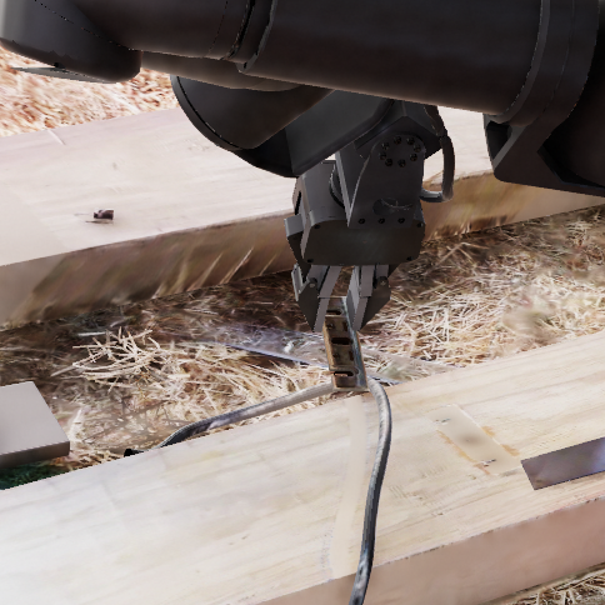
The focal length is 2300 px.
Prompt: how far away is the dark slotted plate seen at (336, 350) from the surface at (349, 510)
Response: roughly 0.12 metres

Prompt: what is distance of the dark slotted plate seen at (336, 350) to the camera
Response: roughly 1.60 metres

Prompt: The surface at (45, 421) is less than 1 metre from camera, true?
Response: nope

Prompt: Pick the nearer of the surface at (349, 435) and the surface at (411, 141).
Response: the surface at (411, 141)

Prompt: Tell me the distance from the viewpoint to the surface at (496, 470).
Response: roughly 1.60 metres

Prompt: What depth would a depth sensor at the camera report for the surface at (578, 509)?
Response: roughly 1.59 metres

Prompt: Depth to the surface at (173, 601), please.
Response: roughly 1.45 metres

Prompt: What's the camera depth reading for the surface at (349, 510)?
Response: roughly 1.55 metres

